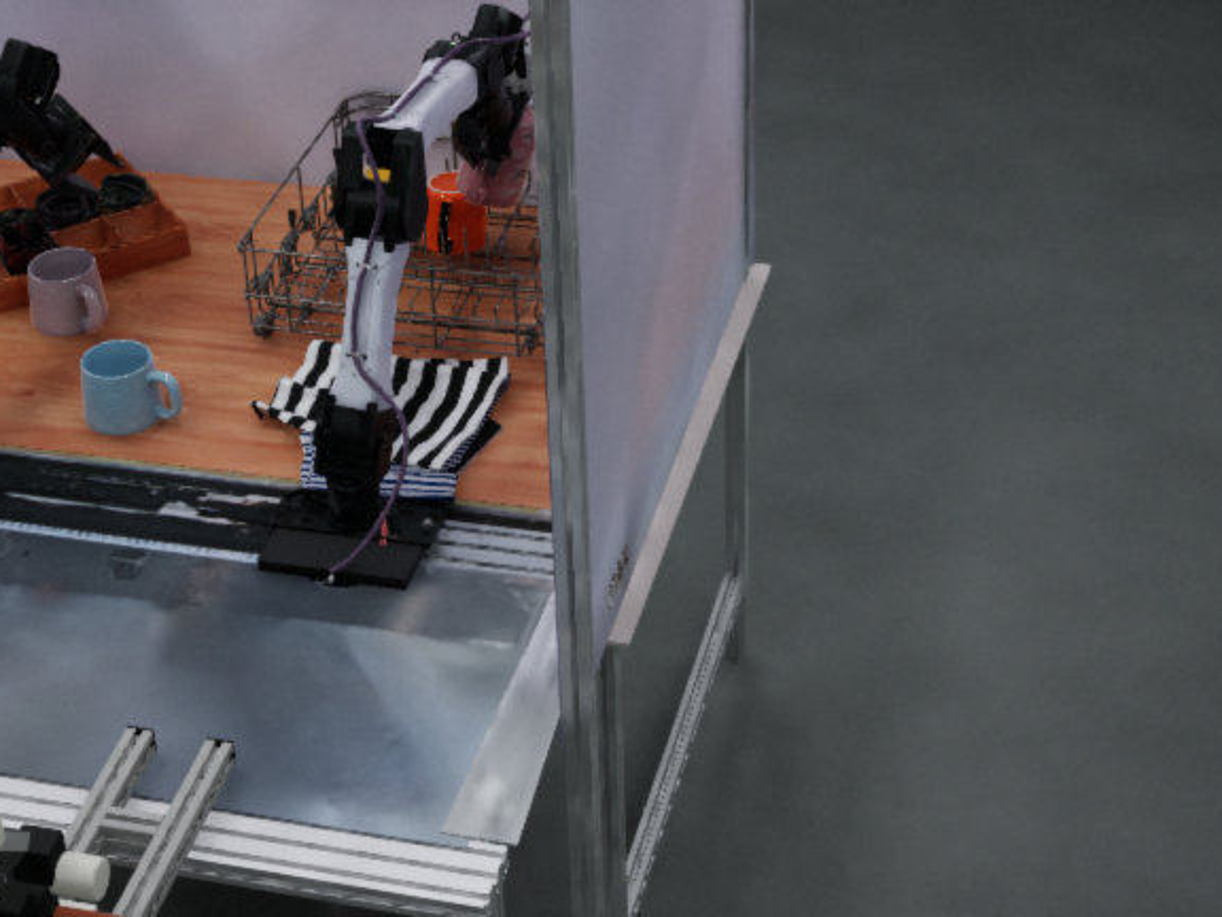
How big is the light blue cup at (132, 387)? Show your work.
True size ≈ 12.6 cm
Edge pixels: (80, 387), (180, 387)
Size in the image = 180 − 80 = 100 px
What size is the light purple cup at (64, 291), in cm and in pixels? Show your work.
True size ≈ 9.6 cm
Edge pixels: (29, 298), (101, 285)
Size in the image = √((101 − 29)² + (298 − 285)²) = 73 px
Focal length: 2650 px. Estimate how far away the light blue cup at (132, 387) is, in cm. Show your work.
Depth = focal length × true size ÷ size in the image = 2650 × 12.6 ÷ 100 = 333.9 cm
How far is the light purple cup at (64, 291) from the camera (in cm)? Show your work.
Depth = focal length × true size ÷ size in the image = 2650 × 9.6 ÷ 73 = 348.5 cm
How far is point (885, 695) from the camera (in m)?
3.97
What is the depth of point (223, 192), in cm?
381.8
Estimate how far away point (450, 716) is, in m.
2.83
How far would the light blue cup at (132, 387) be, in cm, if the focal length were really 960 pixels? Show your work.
Depth = focal length × true size ÷ size in the image = 960 × 12.6 ÷ 100 = 121.0 cm
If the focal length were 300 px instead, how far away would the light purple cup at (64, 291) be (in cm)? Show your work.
Depth = focal length × true size ÷ size in the image = 300 × 9.6 ÷ 73 = 39.5 cm
